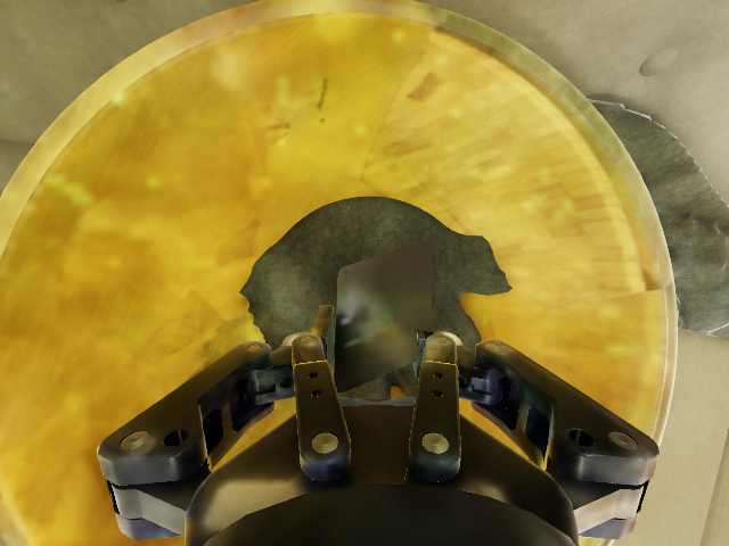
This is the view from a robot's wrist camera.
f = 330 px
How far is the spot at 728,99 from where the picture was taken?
~20.3 cm
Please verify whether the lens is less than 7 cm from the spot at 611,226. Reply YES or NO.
NO
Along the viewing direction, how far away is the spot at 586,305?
~19.2 cm
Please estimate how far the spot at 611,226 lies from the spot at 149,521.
~21.3 cm
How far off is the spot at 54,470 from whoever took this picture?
~12.5 cm
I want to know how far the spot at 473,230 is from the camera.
~22.8 cm
